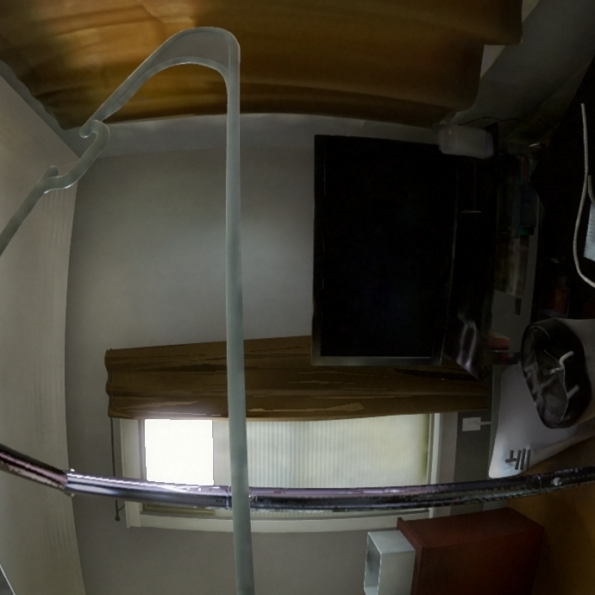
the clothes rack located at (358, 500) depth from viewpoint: 37 centimeters
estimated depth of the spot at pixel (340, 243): 166 centimeters
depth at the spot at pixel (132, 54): 111 centimeters
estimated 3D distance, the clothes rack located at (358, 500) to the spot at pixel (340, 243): 136 centimeters
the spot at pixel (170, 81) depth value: 125 centimeters
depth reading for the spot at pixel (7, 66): 119 centimeters
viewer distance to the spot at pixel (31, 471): 29 centimeters
